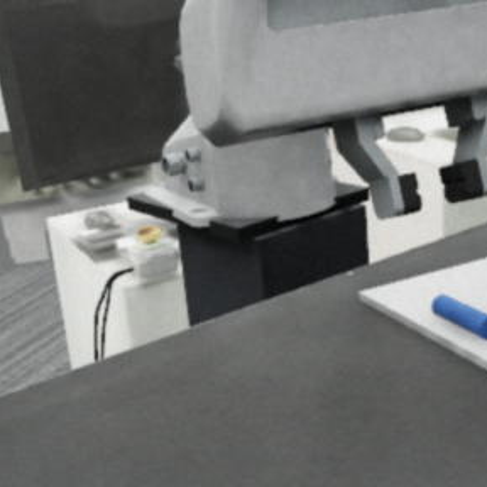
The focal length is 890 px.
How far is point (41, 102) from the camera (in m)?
1.53
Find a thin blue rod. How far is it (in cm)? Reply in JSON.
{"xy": [450, 311], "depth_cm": 57.2}
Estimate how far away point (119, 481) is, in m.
0.45
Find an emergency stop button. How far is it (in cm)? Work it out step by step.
Position in the image: (154, 262)
Endpoints: (147, 226), (155, 275)
Apparent size = √((155 - 147)² + (275 - 226)²) = 50 px
Actual size ≈ 8.3 cm
Depth = focal length × actual size / apparent size = 890 × 8.3 / 50 = 147.7 cm
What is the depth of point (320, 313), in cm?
63.5
